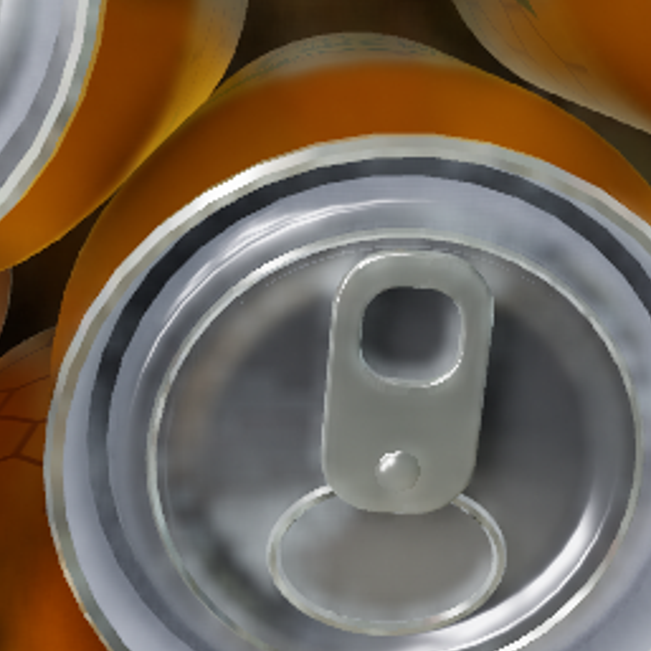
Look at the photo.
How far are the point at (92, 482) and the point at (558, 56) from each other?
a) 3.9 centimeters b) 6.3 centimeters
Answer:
b) 6.3 centimeters
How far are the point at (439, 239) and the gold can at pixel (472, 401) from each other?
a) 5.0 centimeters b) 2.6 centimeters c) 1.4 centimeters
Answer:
c) 1.4 centimeters
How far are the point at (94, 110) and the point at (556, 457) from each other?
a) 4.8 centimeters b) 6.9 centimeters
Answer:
a) 4.8 centimeters
